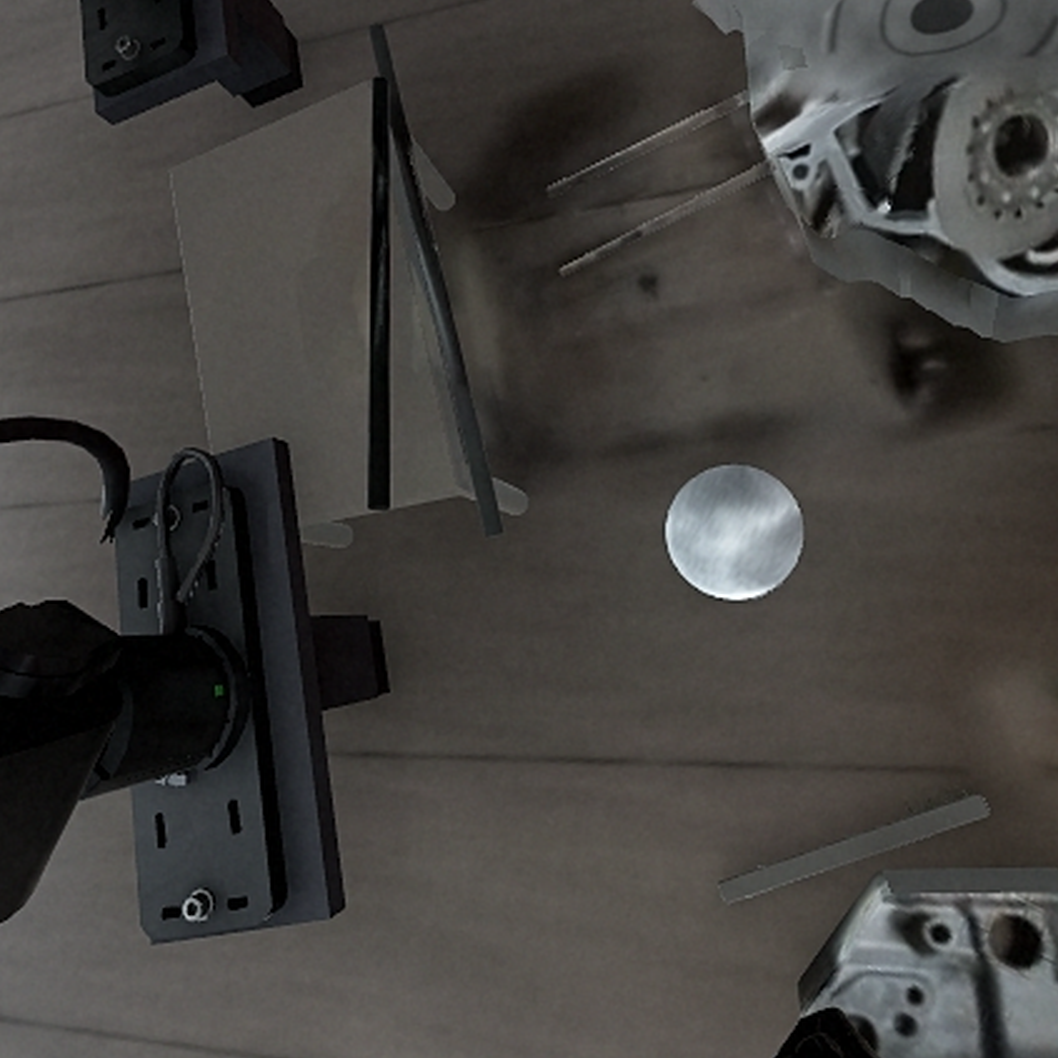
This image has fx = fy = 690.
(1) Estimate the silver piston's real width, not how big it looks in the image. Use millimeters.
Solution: 63 millimeters
